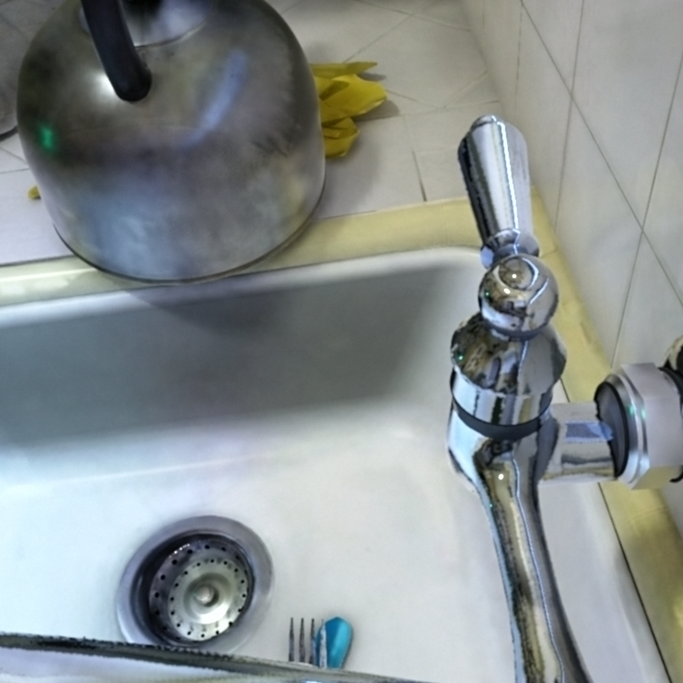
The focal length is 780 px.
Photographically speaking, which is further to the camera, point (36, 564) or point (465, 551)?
point (36, 564)

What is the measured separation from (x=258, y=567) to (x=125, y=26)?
359 millimetres

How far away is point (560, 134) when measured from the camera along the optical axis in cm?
43.9

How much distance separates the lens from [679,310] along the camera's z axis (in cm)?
30.9

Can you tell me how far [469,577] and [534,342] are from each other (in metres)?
0.354

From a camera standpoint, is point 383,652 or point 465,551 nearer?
point 383,652

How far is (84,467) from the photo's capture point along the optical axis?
61.0cm

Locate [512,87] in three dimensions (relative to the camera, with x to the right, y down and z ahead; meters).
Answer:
(0.117, -0.173, 0.537)

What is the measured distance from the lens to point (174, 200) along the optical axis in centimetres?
43.4

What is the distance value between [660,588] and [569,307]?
16.4 cm

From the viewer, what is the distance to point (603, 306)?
1.322ft

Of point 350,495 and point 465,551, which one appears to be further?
point 350,495

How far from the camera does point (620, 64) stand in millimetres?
338

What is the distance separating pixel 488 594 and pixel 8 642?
41.1 centimetres

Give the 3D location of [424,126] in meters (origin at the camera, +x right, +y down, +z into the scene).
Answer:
(0.061, -0.157, 0.575)

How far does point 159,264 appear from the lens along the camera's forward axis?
0.471 m

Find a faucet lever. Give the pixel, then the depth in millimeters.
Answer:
(533, 302), 186 millimeters

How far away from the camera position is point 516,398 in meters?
0.201

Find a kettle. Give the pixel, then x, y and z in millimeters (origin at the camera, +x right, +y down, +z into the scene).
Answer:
(192, 169), at (-81, -94, 426)
